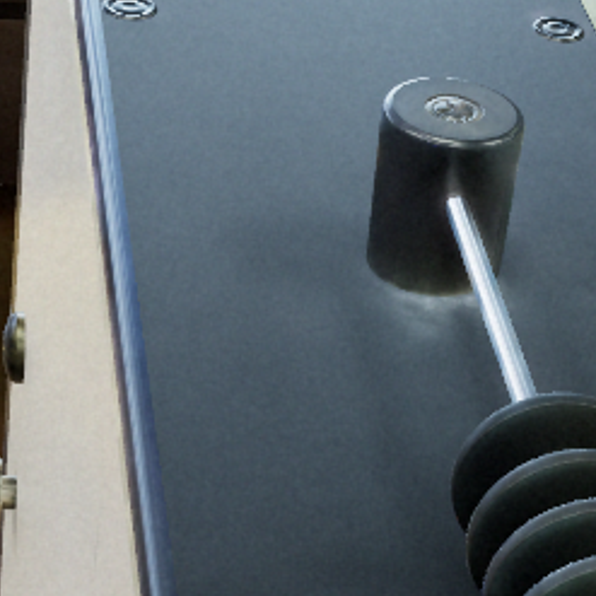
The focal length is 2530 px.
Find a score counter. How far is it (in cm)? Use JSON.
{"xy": [450, 160], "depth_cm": 45.5}
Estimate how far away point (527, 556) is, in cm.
36.2
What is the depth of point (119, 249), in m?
0.468
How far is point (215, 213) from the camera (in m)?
0.484
